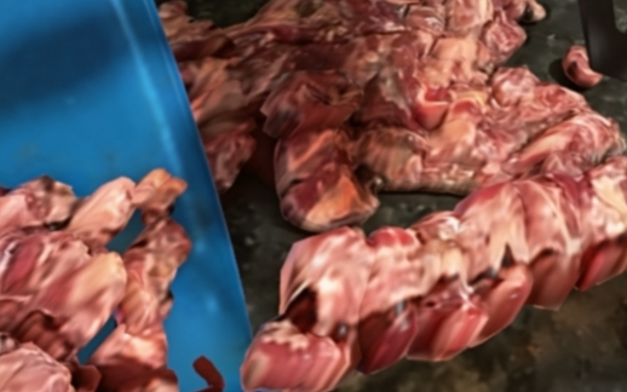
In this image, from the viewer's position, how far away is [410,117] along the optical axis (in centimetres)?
67.9

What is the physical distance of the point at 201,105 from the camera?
0.701m

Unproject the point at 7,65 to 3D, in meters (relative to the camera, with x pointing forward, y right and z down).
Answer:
(0.664, -0.131, -0.056)

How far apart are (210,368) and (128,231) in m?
0.078

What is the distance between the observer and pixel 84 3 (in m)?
0.657

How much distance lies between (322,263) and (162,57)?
258 mm

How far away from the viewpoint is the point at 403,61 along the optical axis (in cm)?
67.4

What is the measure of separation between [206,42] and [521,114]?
147 mm

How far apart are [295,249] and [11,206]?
0.239 meters

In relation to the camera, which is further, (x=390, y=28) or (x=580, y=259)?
(x=390, y=28)

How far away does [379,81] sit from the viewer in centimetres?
67.6

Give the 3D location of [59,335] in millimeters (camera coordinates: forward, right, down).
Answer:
(604, -99, 55)

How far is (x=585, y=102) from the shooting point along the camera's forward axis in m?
0.679

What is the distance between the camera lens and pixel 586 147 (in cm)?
65.6

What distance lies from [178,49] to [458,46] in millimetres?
130

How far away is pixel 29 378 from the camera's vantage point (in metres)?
0.571

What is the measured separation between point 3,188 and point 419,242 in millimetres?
281

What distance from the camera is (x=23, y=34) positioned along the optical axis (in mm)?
662

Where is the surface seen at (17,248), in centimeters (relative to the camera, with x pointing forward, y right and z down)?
(61.8, -11.8, 2.1)
